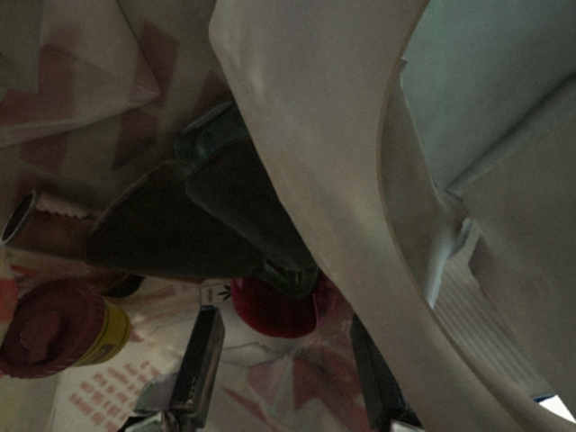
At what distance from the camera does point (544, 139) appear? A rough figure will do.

Around 8 cm

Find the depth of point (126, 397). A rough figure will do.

Around 20 cm

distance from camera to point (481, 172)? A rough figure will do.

Around 22 cm

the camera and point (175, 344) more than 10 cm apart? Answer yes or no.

Yes

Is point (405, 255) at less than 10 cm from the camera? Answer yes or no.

Yes

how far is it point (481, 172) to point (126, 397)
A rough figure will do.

Around 35 cm

